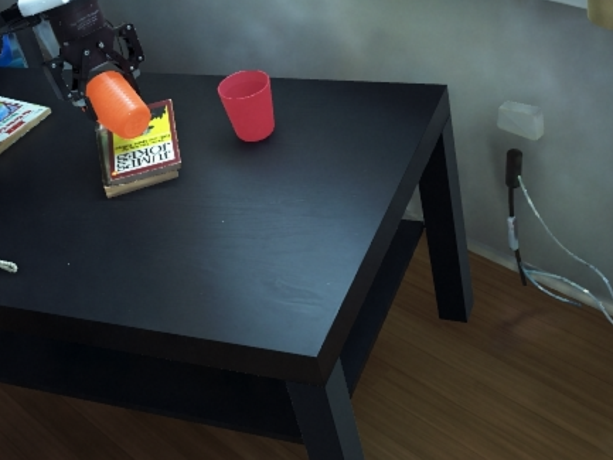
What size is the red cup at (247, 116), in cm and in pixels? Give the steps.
True size ≈ 10.4 cm
Opposite edges: (242, 71), (250, 141)
Apparent size = √((250 - 242)² + (141 - 71)²) = 70 px
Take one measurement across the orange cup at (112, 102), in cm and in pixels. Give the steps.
True size ≈ 10.3 cm
Opposite edges: (93, 78), (139, 135)
Apparent size = √((139 - 93)² + (135 - 78)²) = 73 px
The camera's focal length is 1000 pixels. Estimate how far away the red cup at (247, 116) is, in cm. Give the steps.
Depth = focal length × true size / apparent size = 1000 × 10.4 / 70 = 148.6 cm
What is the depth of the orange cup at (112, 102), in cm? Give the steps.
Depth = focal length × true size / apparent size = 1000 × 10.3 / 73 = 141.1 cm
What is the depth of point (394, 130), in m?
1.419
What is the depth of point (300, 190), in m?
1.354
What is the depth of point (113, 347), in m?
1.255
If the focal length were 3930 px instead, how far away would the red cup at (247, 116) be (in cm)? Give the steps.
Depth = focal length × true size / apparent size = 3930 × 10.4 / 70 = 583.9 cm
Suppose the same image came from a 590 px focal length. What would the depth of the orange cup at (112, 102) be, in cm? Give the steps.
Depth = focal length × true size / apparent size = 590 × 10.3 / 73 = 83.2 cm
